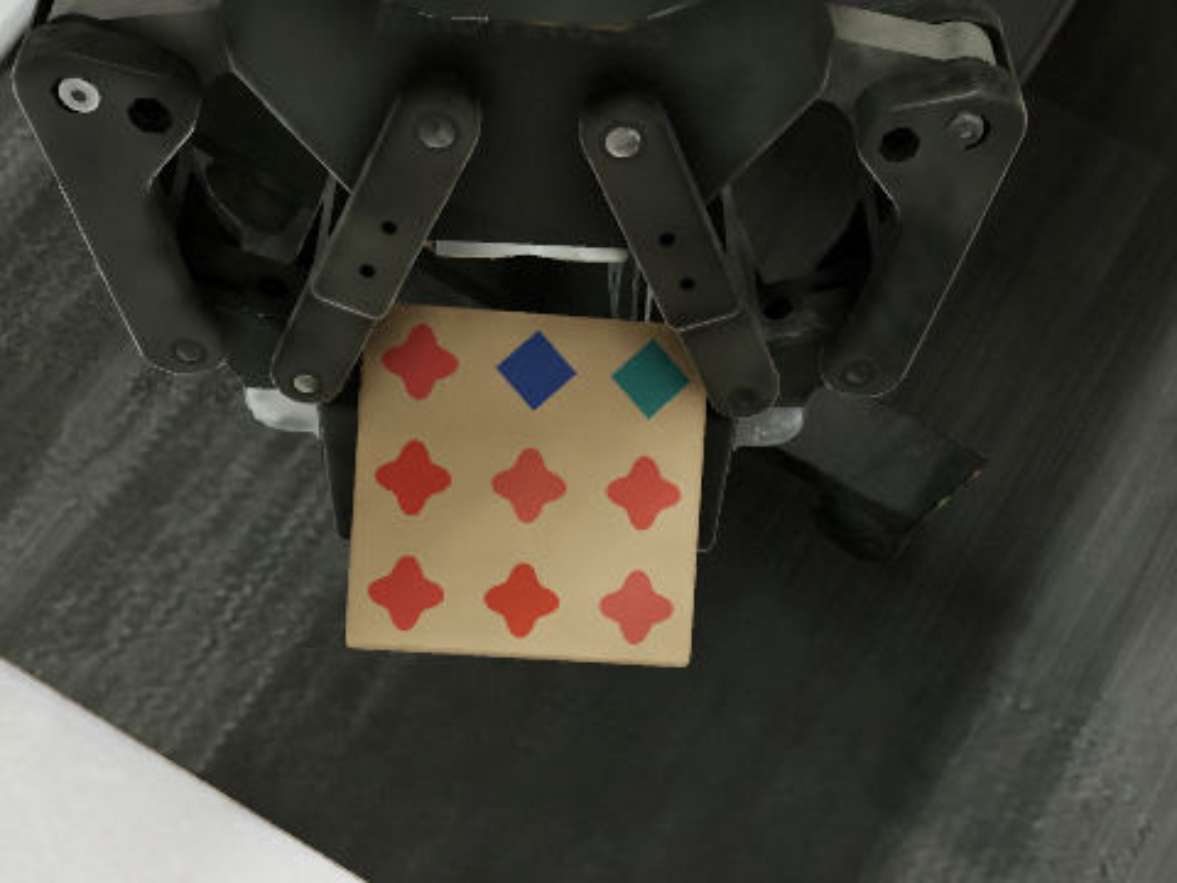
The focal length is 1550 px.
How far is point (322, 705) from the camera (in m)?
1.112
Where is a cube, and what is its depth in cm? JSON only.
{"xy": [577, 472], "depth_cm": 25.8}
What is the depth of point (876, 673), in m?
1.148
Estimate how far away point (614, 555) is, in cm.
25.9
